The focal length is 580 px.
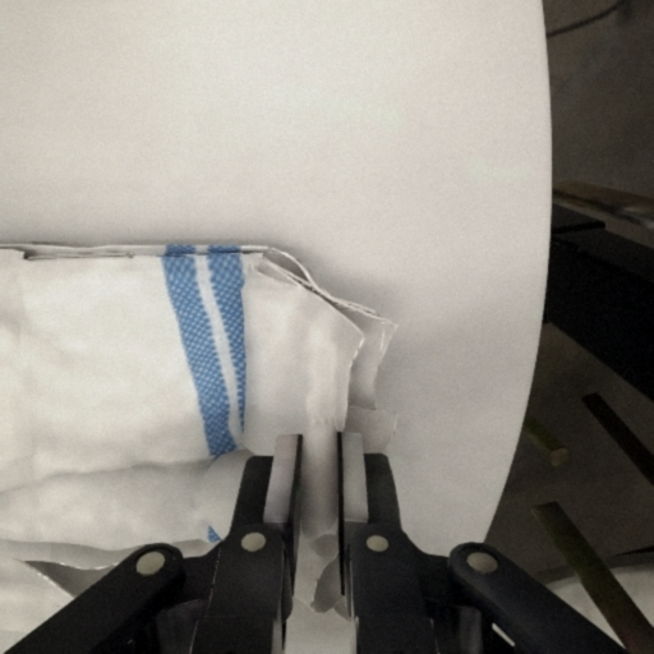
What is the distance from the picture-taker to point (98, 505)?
200 millimetres

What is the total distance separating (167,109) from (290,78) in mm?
42

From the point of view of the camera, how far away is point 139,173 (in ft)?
0.654

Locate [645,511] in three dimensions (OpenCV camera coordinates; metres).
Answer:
(0.679, 0.393, 1.241)

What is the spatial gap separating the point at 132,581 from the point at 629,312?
0.359 metres

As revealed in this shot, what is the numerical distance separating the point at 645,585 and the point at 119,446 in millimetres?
750

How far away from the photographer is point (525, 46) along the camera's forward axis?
0.198 metres

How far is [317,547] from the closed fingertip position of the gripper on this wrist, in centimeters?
2.9

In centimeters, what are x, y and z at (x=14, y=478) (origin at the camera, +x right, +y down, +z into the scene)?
(-10.1, 4.9, 18.9)

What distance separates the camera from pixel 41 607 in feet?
0.711

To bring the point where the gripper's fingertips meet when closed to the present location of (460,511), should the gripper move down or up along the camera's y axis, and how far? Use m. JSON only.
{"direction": "down", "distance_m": 0.051}

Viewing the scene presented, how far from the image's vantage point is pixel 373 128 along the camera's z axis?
203 mm

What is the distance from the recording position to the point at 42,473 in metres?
0.193

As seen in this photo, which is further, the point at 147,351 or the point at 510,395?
the point at 510,395

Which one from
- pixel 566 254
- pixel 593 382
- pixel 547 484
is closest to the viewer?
pixel 566 254

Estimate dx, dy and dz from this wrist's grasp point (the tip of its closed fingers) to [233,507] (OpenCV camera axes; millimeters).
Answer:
(-29, 24, 33)

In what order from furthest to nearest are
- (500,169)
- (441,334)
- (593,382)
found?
(593,382)
(441,334)
(500,169)

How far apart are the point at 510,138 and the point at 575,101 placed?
0.805m

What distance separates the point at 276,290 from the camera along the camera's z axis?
6.96 inches

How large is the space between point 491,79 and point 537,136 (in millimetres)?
27

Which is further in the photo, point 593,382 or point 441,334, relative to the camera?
point 593,382

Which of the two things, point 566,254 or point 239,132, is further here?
point 566,254

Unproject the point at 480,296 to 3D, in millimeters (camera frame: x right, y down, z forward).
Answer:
(61, -12, 232)

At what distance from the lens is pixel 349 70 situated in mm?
195

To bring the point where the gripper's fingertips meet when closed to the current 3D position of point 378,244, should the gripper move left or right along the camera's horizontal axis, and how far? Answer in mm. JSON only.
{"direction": "right", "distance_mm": 21}

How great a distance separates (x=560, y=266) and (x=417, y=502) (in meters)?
0.270

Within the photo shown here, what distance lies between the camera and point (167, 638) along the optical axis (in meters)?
0.108
